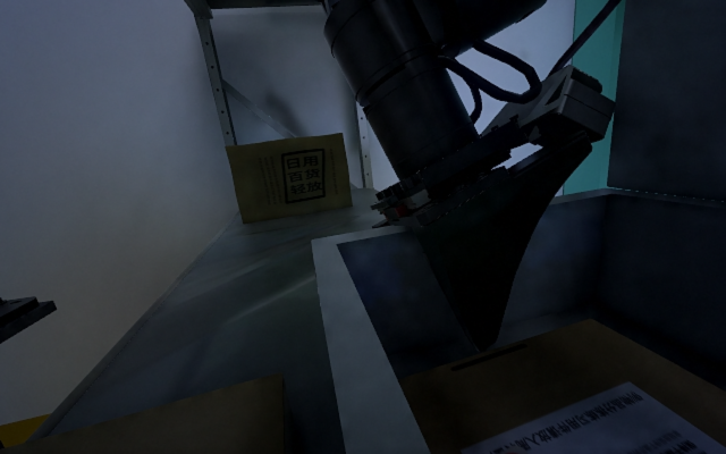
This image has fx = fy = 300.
Question: i need the depth for the brown box seen at 285,181
Answer: 652 mm

Question: i need the depth for the surface at 624,287
Answer: 206 mm

Question: i need the depth for the surface at 192,86
Answer: 837 mm

Question: i need the depth for the grey metal rack seen at 204,14
Answer: 747 mm

